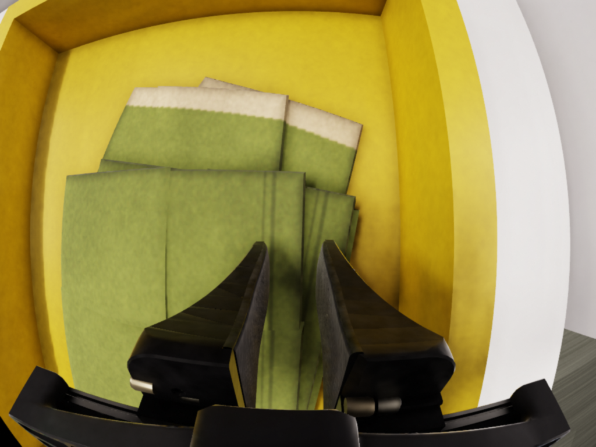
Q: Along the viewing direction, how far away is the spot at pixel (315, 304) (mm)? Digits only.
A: 140
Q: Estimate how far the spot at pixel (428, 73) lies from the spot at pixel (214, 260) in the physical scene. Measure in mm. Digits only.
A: 130
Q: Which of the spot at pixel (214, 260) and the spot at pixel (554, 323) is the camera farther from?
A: spot at pixel (554, 323)
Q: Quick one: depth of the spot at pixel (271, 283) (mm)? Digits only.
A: 135
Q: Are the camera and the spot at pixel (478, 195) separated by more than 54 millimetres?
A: yes
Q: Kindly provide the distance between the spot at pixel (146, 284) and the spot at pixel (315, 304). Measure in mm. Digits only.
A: 83
